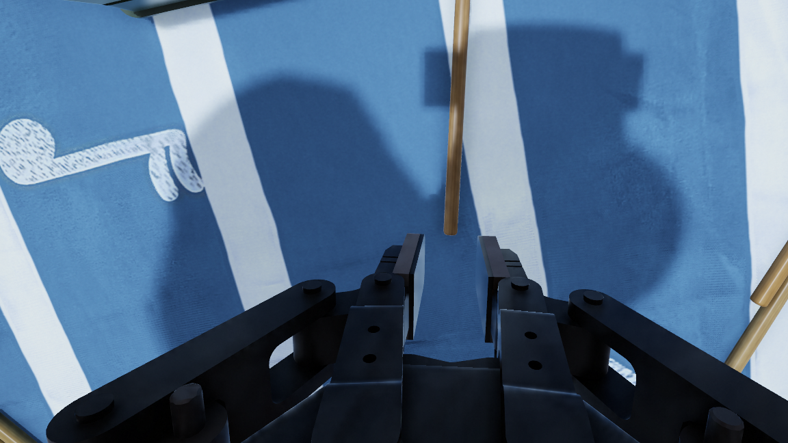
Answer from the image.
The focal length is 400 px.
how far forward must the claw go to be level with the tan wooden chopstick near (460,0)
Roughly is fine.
5 centimetres
